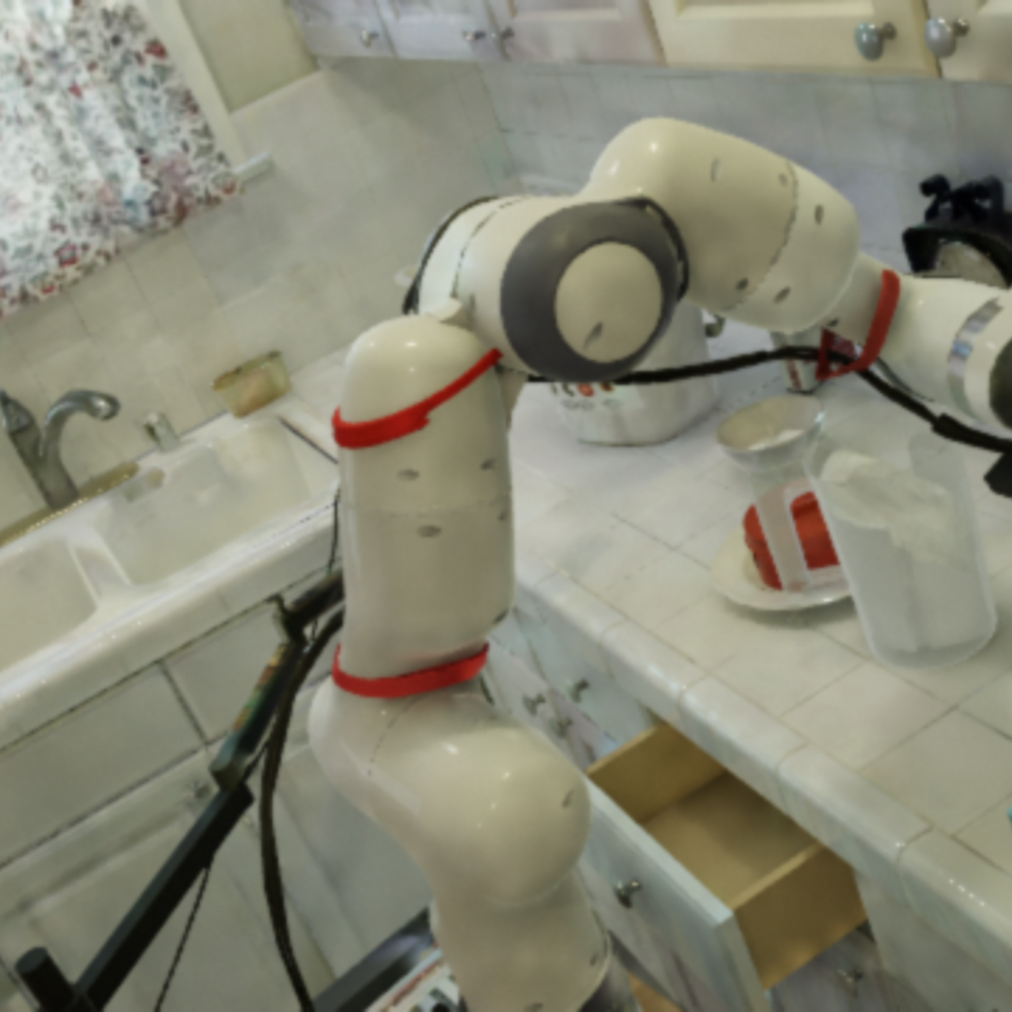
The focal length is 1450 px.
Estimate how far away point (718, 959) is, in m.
1.252
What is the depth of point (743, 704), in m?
1.330
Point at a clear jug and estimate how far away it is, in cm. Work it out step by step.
Position in the image: (917, 602)
Endpoints: (841, 422), (923, 669)
Size in the image = sqrt((923 - 841)**2 + (669 - 422)**2) = 260 px
Physical size ~ 22.8 cm
Depth = focal length * physical size / size in the image = 1450 * 22.8 / 260 = 127.2 cm
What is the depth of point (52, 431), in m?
2.344
